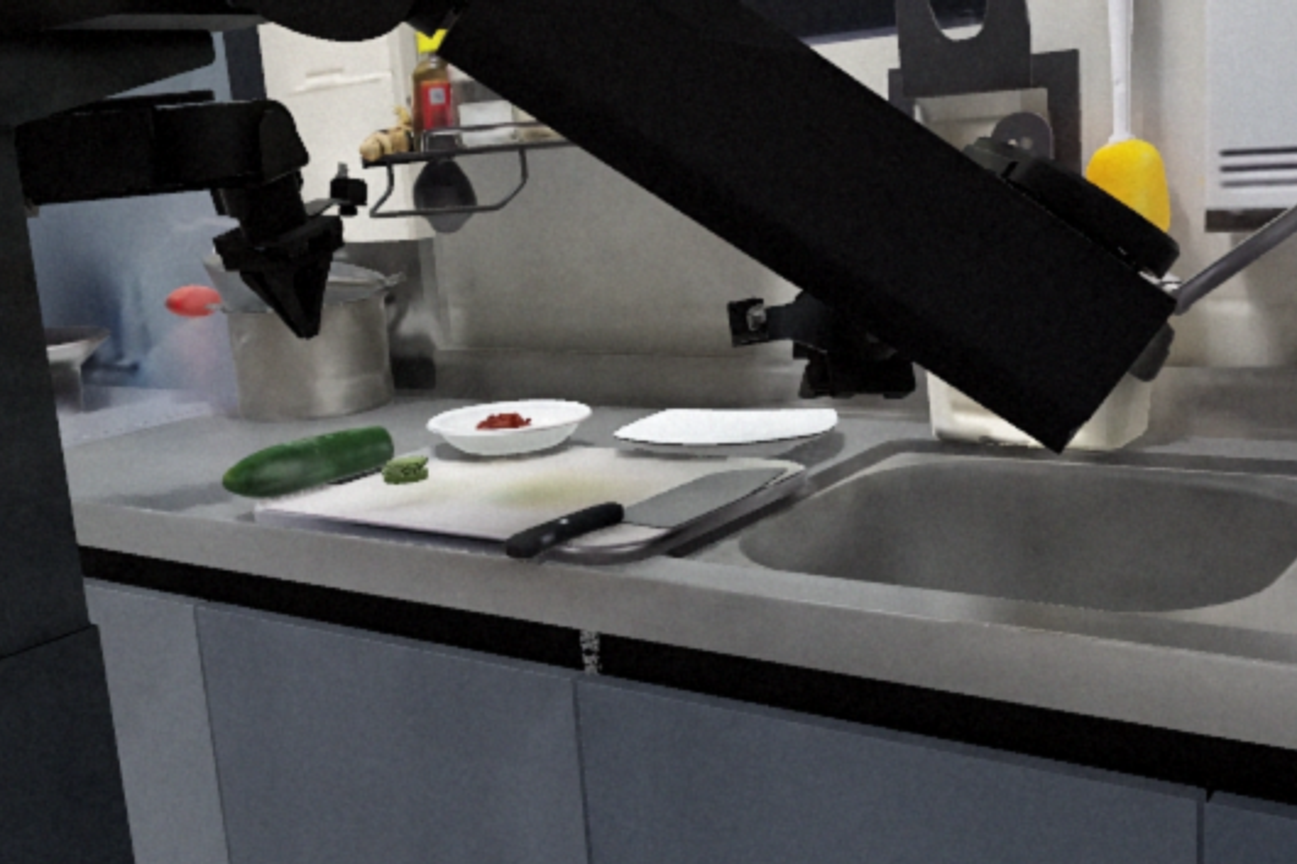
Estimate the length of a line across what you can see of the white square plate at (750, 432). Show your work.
True size: about 18.9 cm
Edges: (614, 433), (828, 433)
Size in the image = 828 - 614 = 214 px
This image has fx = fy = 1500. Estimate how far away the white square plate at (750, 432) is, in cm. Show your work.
Depth = focal length * true size / size in the image = 1500 * 18.9 / 214 = 132.5 cm
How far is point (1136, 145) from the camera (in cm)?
119.7
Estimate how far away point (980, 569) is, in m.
1.248
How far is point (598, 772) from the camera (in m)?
1.017
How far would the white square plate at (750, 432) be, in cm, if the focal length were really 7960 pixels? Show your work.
Depth = focal length * true size / size in the image = 7960 * 18.9 / 214 = 703.0 cm
